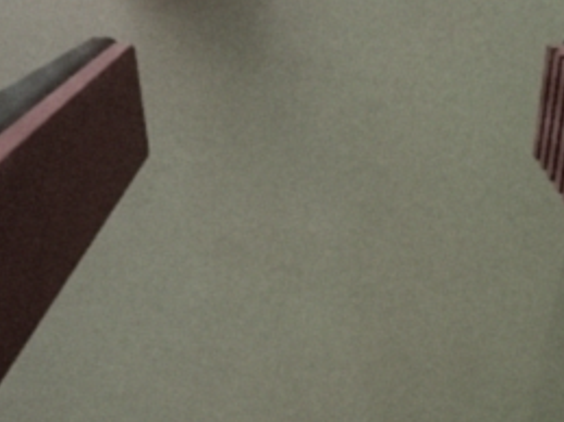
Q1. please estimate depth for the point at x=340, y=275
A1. about 198 mm

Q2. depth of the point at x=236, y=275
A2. about 197 mm

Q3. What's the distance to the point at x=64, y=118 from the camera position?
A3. about 78 mm

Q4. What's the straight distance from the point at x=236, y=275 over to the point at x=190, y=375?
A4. about 30 mm

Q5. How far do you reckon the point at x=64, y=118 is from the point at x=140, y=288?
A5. about 123 mm

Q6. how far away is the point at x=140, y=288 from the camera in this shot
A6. about 196 mm

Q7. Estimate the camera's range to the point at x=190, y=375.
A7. about 193 mm

